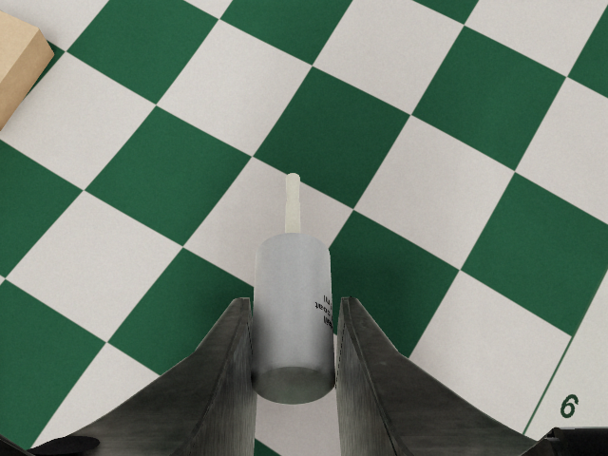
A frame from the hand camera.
**Question:** Work out how far the white cylinder at (302, 319) is from the camera's viewpoint.
**Answer:** 5.2 inches

**Question:** How much distance separates the camera from point (9, 76)?
**Answer:** 8.6 inches

**Question:** Point (54, 230) is less than 7 inches from camera, true?
**Answer:** No

**Question:** Point (120, 416) vs point (64, 194): is the first one farther from the camera?
**Answer:** No

